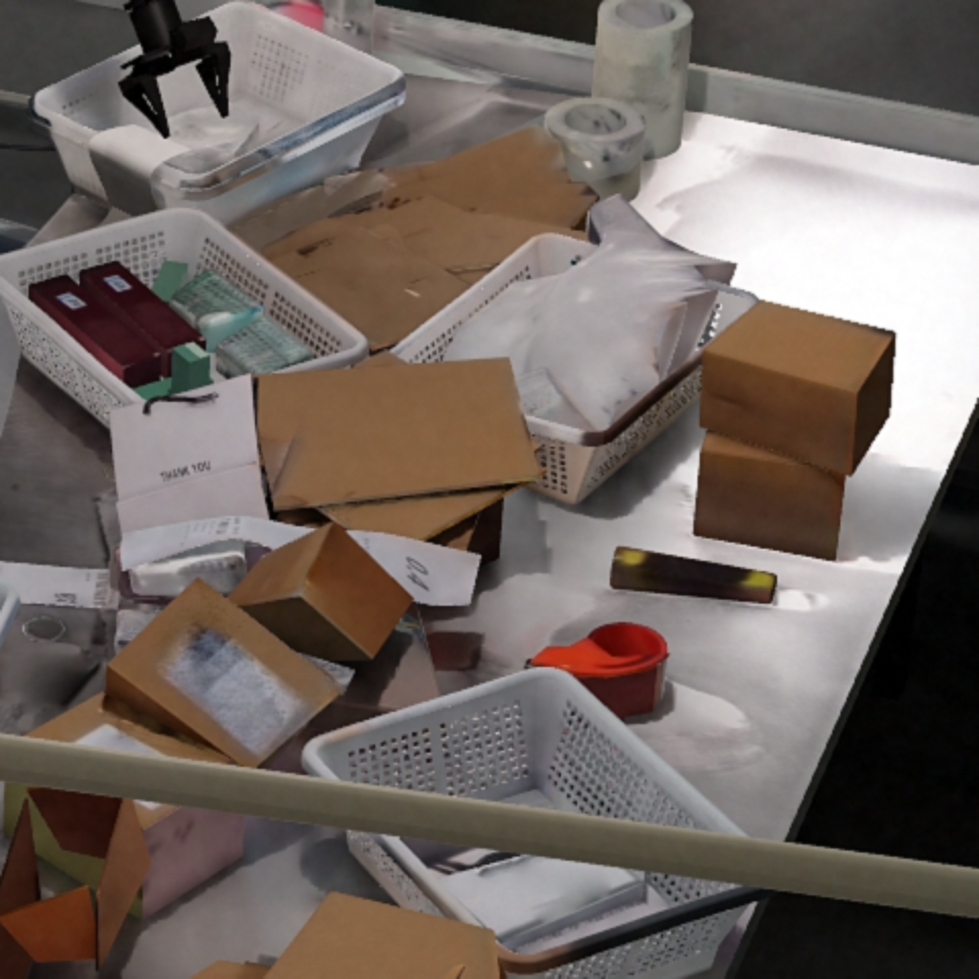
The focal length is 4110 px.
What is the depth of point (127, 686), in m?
4.068
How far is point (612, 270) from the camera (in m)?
4.773
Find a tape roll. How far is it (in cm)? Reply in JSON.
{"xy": [594, 115], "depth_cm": 526.7}
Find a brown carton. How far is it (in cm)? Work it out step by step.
Location: (221, 655)
Edges: (143, 630), (305, 726)
Apparent size = √((305 − 143)² + (726 − 630)²) = 188 px
True size ≈ 19.0 cm
Distance = focal length × true size ÷ apparent size = 4110 × 19.0 ÷ 188 = 415.4 cm
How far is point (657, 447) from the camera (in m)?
4.737
